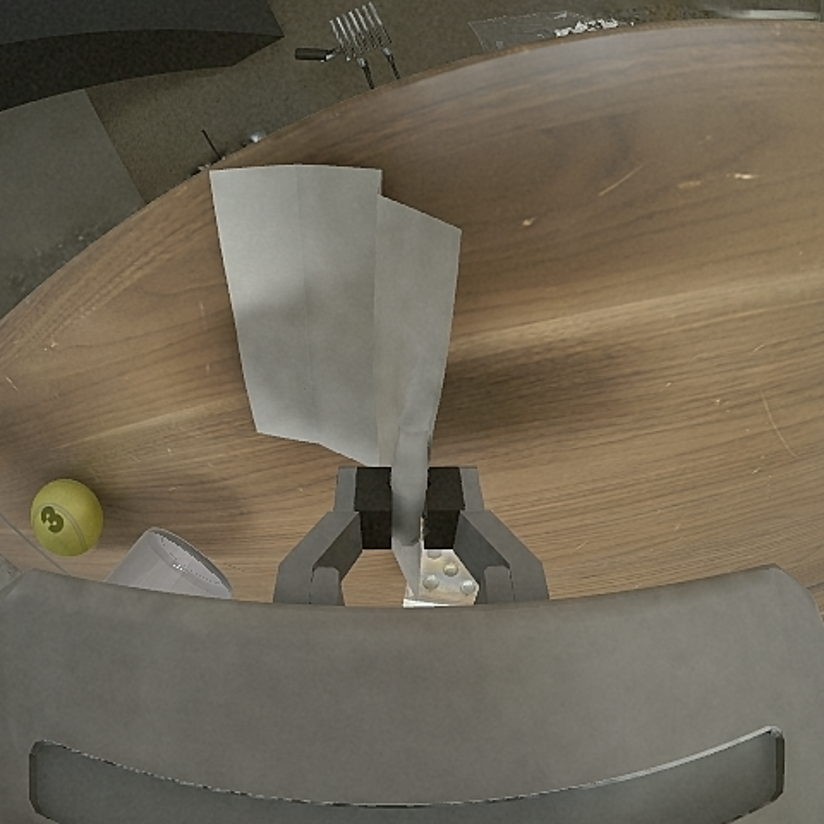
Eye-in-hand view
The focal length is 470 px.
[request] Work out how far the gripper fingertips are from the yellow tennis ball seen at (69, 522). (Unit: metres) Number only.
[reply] 0.315
